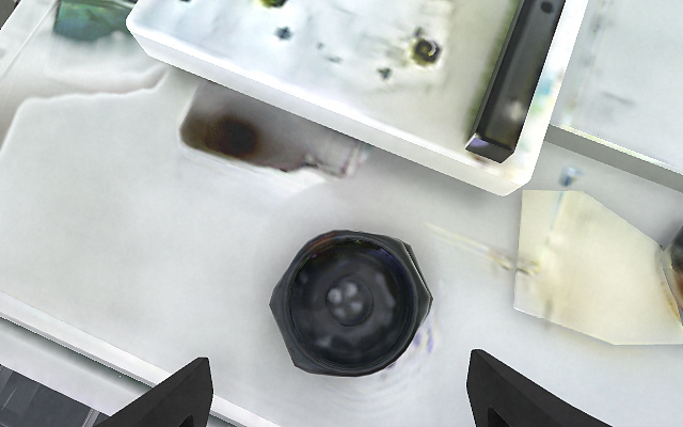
If I want the fingers aimed exactly at the surface at <632, 17>, how do I shift them without going forward in inches? Leave out the unit. Use signs: + is left and down.

-5, -4

Q: lateral offset of the surface at <651, 359> from the end effector's fingertips. Report lengths in inches. Leave out the unit. Count left as positive.

-5

In which direction and by how much should the end effector translate sideways to align with the surface at <591, 271> in inches? Leave out the unit. Use signs: + is left.

-4

I need to know whether the round black housing at pixel <349, 293> is less than 2 inches from the hand's fingertips. Answer yes or no.

yes

Distance from the jaw tips to the surface at <591, 271> along the approach axis in inches? Leave out the unit.

2

What's the depth to the surface at <632, 17> in inches? Leave out the unit.

6

